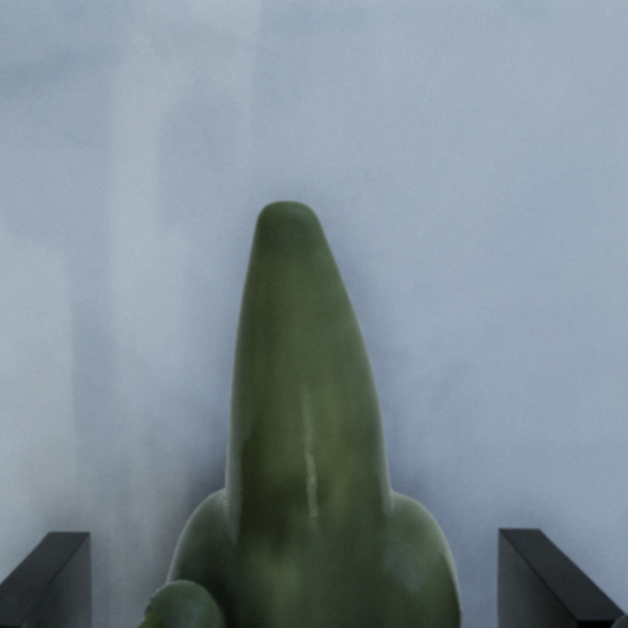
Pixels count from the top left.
Follow the gripper's pointing line: does it get within 2cm of the surface at (554, 493)? Answer yes or no. No.
Is the gripper currently to the right of the surface at (0, 407), so that it must move left? Answer yes or no. Yes.
By how much should the gripper move forward to bring its tips level with the surface at (0, 407)? 0.5cm.
What is the vertical displacement of the surface at (0, 407) from the gripper axis in the gripper's own frame? 2.9cm up.
How deep is the surface at (554, 493) relative to the fingertips, in the gripper's pointing direction? 1.0cm.
